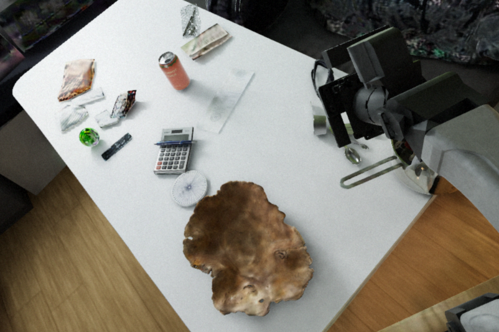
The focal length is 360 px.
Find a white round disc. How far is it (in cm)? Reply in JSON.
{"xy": [194, 189], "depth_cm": 96.3}
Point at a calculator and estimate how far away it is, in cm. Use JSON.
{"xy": [168, 156], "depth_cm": 104.4}
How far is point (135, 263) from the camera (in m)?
1.730
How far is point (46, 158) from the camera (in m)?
2.125
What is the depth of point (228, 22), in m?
1.342
